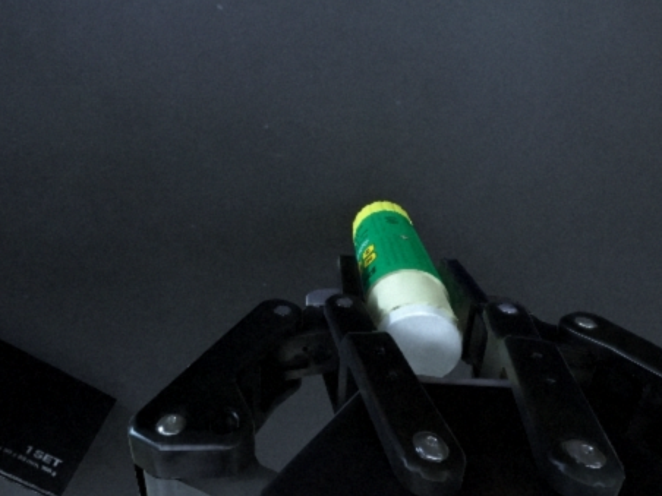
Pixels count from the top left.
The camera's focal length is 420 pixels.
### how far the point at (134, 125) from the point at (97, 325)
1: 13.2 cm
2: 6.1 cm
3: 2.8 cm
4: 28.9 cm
1

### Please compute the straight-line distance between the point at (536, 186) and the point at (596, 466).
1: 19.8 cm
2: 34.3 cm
1

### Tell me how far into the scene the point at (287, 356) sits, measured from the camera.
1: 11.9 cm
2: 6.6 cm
1

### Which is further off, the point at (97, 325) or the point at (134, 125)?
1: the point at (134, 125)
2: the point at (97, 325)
2

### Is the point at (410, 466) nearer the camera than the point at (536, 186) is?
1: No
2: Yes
2

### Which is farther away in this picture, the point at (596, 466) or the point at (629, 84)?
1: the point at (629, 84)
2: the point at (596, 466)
1

